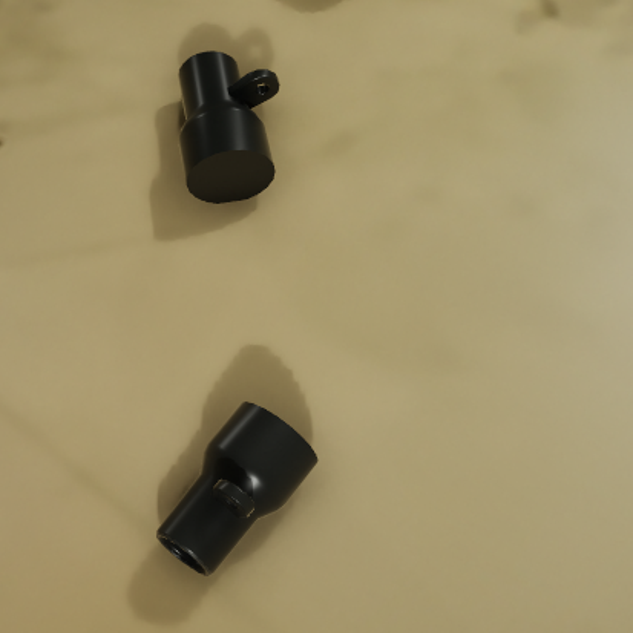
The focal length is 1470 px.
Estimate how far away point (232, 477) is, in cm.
38.0
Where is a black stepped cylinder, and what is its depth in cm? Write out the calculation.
Location: (210, 104)
Endpoints: (229, 55), (229, 201)
Size in the image = 201 - 55 = 146 px
Actual size ~ 4.5 cm
Distance = focal length * actual size / size in the image = 1470 * 4.5 / 146 = 45.3 cm
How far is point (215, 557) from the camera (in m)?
0.378
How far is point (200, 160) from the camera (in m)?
0.424
